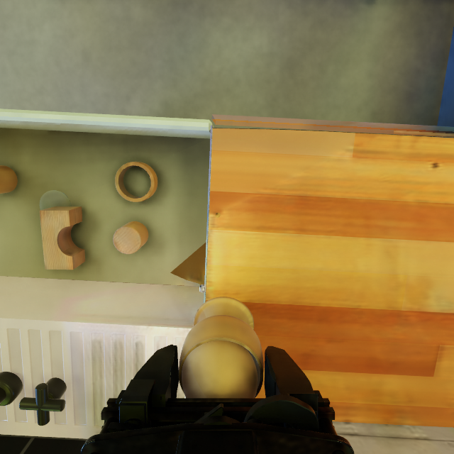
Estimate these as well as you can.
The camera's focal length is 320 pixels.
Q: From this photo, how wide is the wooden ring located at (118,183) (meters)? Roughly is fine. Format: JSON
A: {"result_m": 0.04}
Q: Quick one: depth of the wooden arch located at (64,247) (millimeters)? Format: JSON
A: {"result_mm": 335}
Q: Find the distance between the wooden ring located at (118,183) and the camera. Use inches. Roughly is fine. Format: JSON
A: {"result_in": 13}
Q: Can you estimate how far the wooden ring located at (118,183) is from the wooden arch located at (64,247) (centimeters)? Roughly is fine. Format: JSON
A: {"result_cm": 9}
